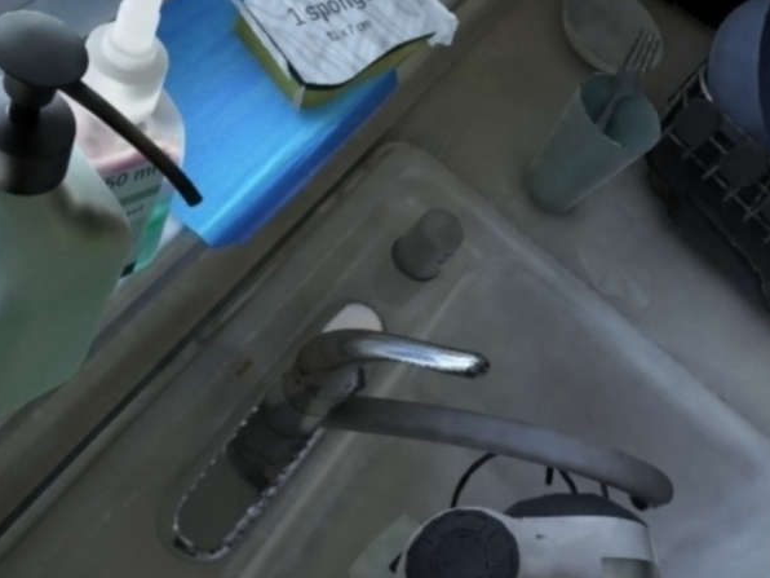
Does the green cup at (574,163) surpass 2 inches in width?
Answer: Yes.
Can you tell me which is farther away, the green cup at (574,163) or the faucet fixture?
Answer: The green cup.
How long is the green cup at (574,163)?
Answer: 5.2 inches.
